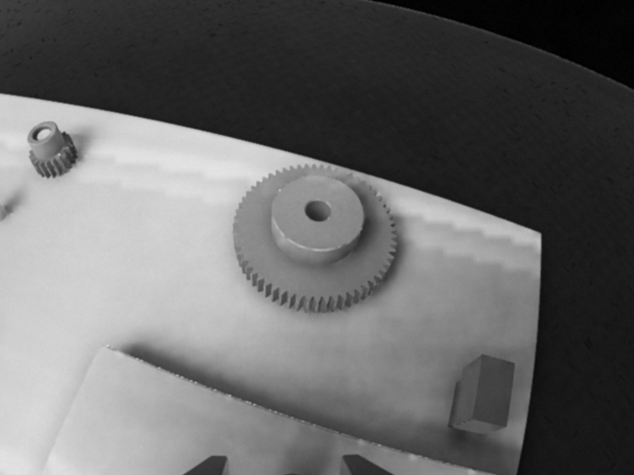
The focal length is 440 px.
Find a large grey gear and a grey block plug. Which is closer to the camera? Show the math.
Large grey gear: at (279, 243), depth ≈ 15.7 cm
Grey block plug: at (489, 414), depth ≈ 11.4 cm
Comparison: 11.4 < 15.7
Closer to the camera: grey block plug
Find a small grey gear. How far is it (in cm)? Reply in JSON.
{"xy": [57, 155], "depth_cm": 18.4}
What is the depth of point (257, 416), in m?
0.128
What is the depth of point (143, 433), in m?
0.125
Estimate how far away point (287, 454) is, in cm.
12.2
